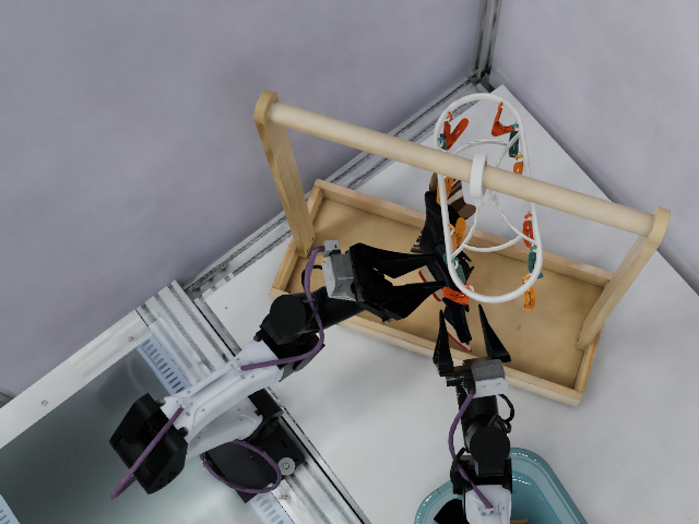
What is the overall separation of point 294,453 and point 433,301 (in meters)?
0.37

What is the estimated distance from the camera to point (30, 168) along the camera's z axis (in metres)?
1.26

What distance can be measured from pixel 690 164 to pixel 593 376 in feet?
1.35

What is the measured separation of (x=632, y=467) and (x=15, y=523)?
106.1 centimetres

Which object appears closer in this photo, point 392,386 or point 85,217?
point 85,217

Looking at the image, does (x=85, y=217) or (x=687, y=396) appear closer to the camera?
(x=85, y=217)

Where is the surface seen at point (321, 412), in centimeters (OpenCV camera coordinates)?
(-4.9, 26.4, 174.3)

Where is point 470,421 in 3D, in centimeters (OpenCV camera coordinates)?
(17.4, 23.1, 142.9)

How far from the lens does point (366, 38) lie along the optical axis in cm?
158.5

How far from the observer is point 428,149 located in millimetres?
1264

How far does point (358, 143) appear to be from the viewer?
1.28 m

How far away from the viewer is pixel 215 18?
1266mm

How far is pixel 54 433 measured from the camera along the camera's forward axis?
1750 mm

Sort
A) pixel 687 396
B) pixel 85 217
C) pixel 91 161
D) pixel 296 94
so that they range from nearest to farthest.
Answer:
pixel 91 161 → pixel 85 217 → pixel 296 94 → pixel 687 396

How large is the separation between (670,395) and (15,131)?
1162 millimetres

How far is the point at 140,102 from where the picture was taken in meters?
1.30

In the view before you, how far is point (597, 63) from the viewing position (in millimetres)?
1599

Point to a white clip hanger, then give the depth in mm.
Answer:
(532,263), 1352 mm
